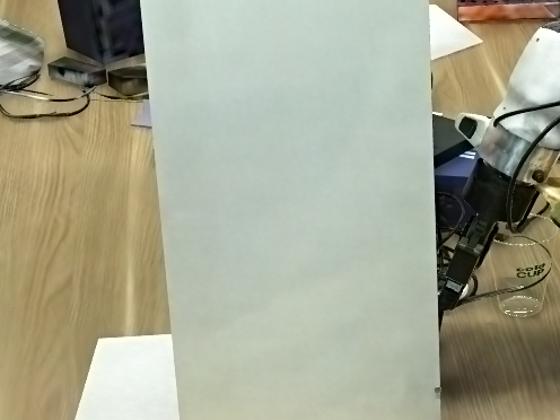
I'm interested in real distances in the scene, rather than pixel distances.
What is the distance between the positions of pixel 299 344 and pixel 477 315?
0.41m

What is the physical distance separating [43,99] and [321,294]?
1.24 meters

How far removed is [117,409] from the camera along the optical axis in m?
2.29

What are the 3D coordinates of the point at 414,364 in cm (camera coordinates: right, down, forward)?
(15.2, 17.3, 213.5)

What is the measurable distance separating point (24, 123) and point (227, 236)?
1.14 m

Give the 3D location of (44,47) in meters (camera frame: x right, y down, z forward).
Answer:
(-0.428, -0.294, 3.450)

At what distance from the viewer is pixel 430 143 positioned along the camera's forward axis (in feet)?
6.63

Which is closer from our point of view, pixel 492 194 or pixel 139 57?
pixel 492 194

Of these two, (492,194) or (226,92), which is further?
(492,194)

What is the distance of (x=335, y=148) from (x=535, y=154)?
0.778ft

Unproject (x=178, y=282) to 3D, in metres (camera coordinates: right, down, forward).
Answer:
(-0.111, 0.080, 2.086)

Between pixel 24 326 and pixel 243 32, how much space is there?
69.9cm

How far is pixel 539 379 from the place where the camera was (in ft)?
7.55

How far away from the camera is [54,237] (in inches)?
107.67

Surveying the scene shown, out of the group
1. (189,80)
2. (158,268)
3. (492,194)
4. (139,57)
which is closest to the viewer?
(189,80)

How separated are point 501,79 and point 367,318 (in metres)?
1.16

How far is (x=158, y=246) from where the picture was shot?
2.69m

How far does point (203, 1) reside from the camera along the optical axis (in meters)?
1.95

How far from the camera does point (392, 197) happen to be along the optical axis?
204.7 centimetres

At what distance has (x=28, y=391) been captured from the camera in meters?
2.35

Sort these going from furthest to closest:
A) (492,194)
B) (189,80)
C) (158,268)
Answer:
(158,268) → (492,194) → (189,80)

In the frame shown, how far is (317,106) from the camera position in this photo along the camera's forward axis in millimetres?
2000

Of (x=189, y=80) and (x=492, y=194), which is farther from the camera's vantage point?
(x=492, y=194)
